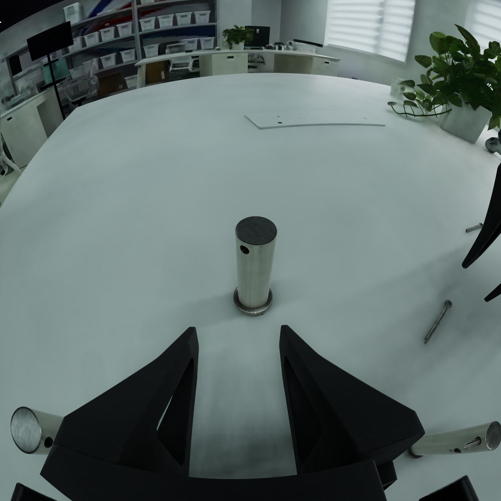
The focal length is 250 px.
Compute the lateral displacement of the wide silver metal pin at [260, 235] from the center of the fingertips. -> 1.1cm to the right
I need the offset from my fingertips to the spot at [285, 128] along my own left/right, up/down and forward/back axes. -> 7.7cm to the right, 11.4cm up, 32.0cm forward
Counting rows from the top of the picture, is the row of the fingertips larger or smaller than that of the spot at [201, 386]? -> smaller
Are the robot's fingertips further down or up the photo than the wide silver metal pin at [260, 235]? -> down
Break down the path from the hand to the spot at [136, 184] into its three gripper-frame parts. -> 11.6cm to the left, 4.7cm up, 17.9cm forward
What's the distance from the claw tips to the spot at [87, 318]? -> 11.7cm
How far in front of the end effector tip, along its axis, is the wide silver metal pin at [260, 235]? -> 1.8cm
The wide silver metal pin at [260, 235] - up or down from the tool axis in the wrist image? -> up
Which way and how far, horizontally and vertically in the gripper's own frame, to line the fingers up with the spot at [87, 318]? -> 11.1cm to the left, 2.1cm down
